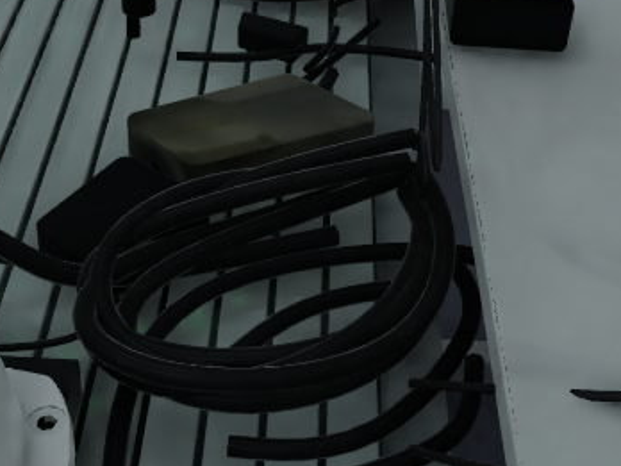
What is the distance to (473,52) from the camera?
2.418 feet

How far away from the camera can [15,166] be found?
74.7cm

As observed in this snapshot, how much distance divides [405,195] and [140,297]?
0.17 meters

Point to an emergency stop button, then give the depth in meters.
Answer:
[502, 2], 0.718 meters

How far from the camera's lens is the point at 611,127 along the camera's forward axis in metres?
0.68

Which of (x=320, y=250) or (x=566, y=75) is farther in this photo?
(x=566, y=75)

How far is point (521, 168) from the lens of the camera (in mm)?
641

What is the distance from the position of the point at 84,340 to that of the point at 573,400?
8.92 inches

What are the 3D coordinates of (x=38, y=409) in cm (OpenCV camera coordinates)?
(-12.1, 7.9, 53.5)

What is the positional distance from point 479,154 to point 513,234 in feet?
0.23

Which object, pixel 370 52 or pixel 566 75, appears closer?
pixel 566 75

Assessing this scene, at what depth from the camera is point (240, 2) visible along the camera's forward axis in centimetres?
92.8

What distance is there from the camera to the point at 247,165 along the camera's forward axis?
71.3 centimetres

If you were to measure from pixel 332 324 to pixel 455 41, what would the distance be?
0.20 meters

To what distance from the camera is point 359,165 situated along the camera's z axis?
2.215ft

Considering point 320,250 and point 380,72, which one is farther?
point 380,72

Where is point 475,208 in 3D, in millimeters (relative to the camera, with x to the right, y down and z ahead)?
(85, -13, 612)

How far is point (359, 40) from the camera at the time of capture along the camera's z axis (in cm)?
86.7
